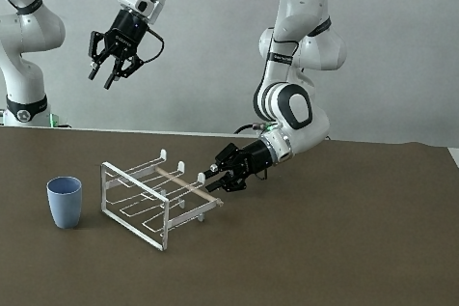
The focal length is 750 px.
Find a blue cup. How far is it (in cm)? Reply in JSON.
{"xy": [66, 197], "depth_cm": 170.5}
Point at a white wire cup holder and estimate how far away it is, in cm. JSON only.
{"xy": [109, 184], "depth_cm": 181.6}
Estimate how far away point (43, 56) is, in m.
2.68
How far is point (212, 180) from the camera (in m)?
1.99
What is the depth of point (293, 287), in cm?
163.0
